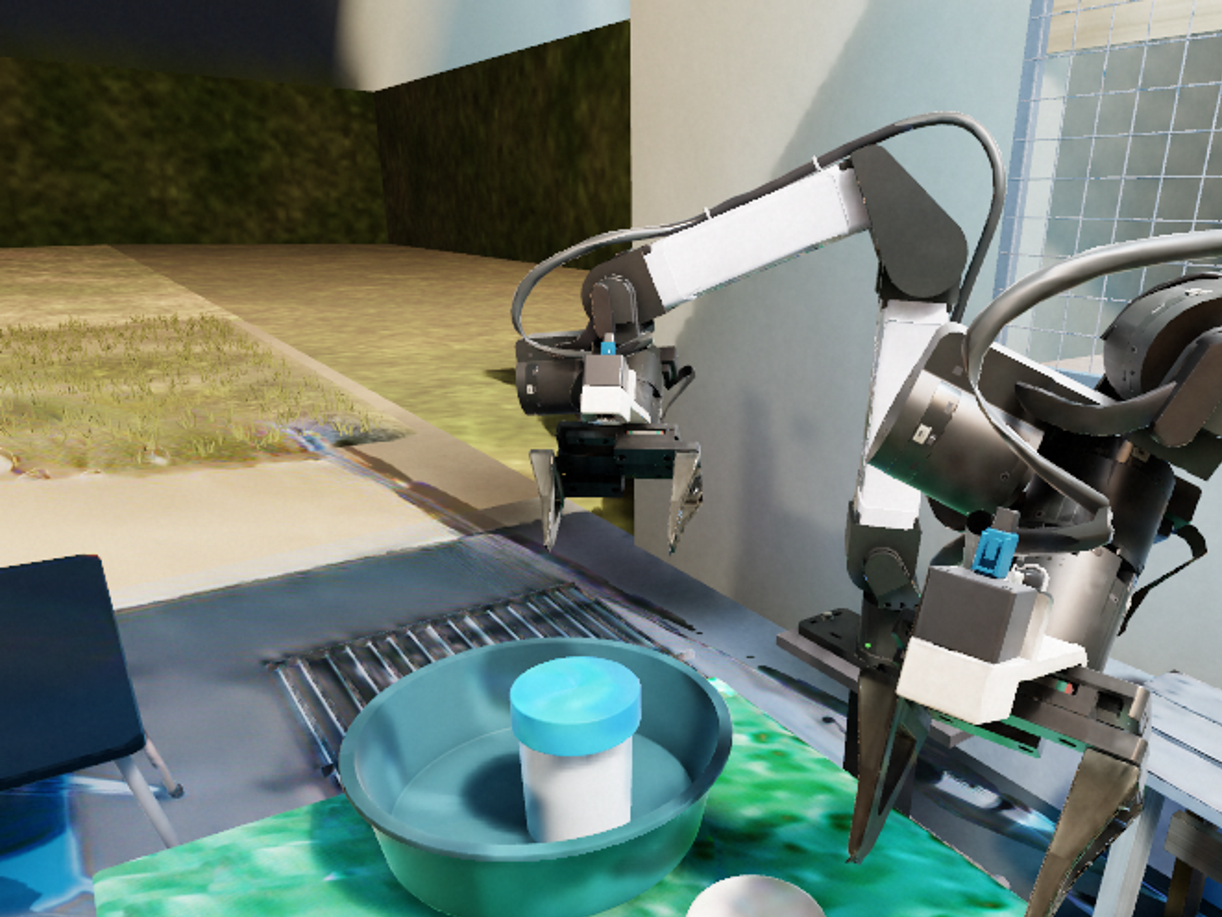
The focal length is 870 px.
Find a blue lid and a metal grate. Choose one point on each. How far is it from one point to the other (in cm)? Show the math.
Blue lid: pixel (566, 723), depth ~ 53.6 cm
Metal grate: pixel (413, 631), depth ~ 215.0 cm
Gap in the image plane ~ 65.7 cm
Depth gap = 215.0 - 53.6 = 161.4 cm
Total distance = sqrt(gap in the image plane**2 + depth gap**2) = sqrt(65.7**2 + 161.4**2) = 174.3 cm
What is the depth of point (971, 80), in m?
1.489
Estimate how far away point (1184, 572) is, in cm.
135.7
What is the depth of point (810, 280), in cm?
188.9
